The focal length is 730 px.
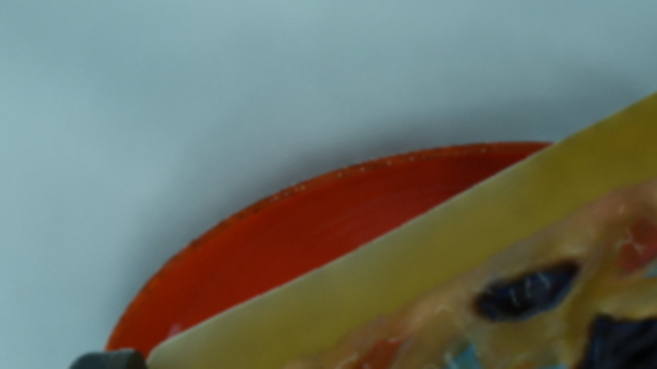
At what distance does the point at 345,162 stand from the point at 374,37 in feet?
0.087

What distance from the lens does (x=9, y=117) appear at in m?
0.147

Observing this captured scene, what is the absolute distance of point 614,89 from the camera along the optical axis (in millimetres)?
129

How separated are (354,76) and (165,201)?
4.9 centimetres

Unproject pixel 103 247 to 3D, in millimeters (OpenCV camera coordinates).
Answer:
(-47, 14, 163)

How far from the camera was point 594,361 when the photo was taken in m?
0.066

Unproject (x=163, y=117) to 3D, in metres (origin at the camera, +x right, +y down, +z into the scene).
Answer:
(-0.031, -0.012, 0.143)

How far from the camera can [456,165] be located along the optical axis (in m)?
0.137

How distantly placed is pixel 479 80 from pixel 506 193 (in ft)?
0.222

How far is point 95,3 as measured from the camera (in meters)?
0.132

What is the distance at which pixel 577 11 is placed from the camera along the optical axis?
4.80 inches

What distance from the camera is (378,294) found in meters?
0.068

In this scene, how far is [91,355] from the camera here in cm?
8.2

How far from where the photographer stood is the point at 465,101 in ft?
0.439

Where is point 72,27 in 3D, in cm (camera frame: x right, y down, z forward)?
(-4.4, -2.7, 13.5)
